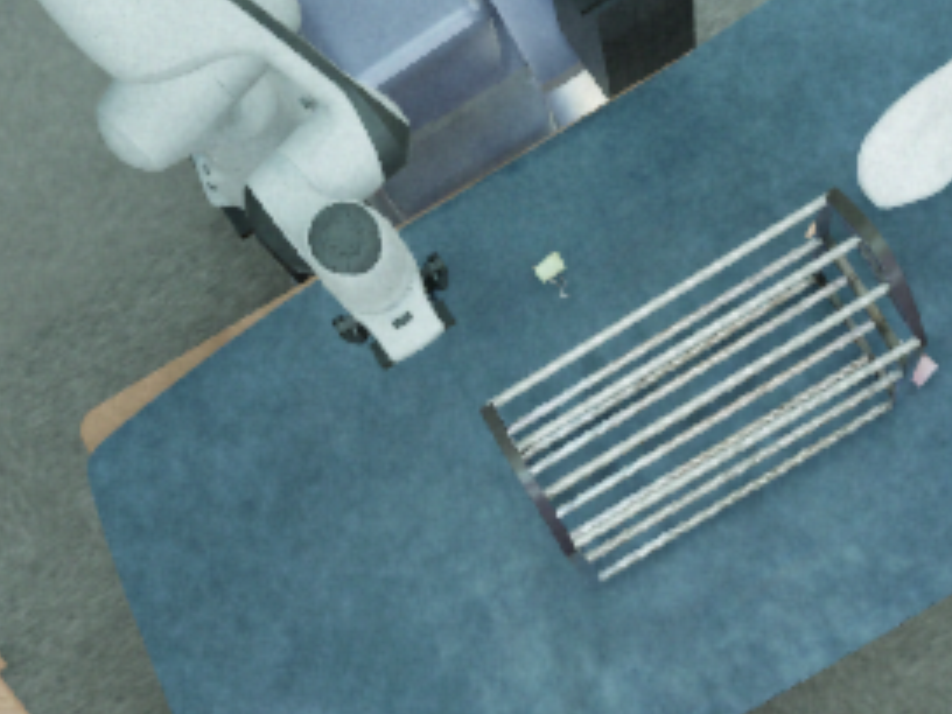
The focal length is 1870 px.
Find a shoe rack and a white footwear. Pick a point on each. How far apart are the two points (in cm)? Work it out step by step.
Shoe rack: at (887, 274), depth ≈ 180.3 cm
White footwear: at (901, 141), depth ≈ 202.4 cm
Gap in the image plane ≈ 18.6 cm
Depth gap = 202.4 − 180.3 = 22.1 cm
Total distance = √(gap in the image plane² + depth gap²) = √(18.6² + 22.1²) = 28.9 cm
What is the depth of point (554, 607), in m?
2.225
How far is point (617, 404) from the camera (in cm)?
224.1
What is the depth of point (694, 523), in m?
2.185
